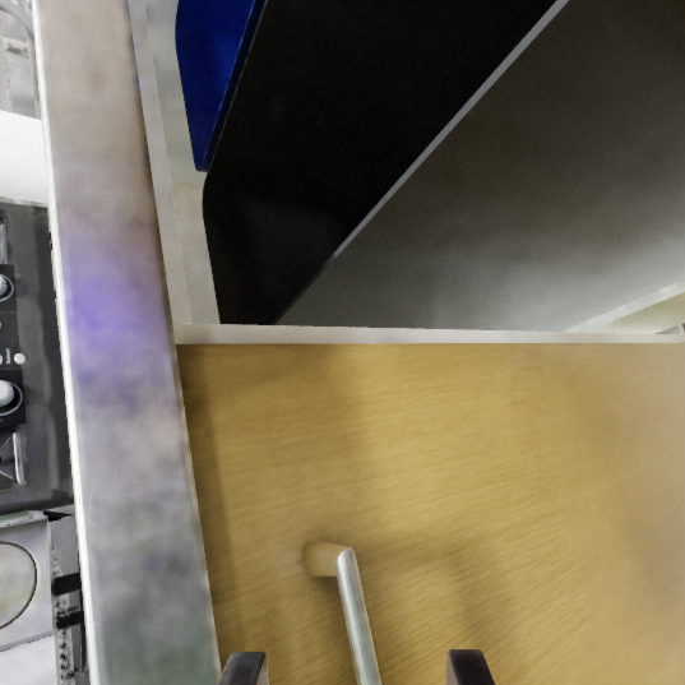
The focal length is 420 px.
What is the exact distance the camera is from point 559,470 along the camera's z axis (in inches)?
12.15

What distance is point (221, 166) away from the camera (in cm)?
49.4

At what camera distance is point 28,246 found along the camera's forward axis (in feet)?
1.22

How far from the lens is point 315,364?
0.23 m

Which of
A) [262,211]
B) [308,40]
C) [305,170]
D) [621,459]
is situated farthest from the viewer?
[262,211]

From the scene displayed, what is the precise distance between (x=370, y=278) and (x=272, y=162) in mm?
261

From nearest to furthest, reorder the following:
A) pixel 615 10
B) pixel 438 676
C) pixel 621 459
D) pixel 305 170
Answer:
1. pixel 615 10
2. pixel 438 676
3. pixel 621 459
4. pixel 305 170

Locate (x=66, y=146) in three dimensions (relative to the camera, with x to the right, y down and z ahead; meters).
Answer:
(-0.107, -0.074, 0.179)

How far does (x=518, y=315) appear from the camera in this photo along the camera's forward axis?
50.6 cm

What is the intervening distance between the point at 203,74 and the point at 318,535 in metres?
0.62

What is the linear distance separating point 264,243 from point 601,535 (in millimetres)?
475

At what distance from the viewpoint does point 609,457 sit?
1.149ft

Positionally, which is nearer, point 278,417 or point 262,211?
point 278,417

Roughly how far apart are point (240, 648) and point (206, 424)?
97 mm

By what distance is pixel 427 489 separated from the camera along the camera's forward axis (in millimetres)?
239

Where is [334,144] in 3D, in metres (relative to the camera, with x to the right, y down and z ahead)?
(-0.007, -0.211, 0.492)

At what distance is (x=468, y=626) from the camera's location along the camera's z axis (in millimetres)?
216

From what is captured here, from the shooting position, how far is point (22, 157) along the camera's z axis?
493 mm

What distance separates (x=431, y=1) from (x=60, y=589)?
582 millimetres

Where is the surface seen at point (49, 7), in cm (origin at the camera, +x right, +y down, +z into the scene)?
(-12.2, -13.7, 20.0)

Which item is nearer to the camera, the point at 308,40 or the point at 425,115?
the point at 308,40

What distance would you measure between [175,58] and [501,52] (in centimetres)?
49.4

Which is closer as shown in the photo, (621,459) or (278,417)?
(278,417)
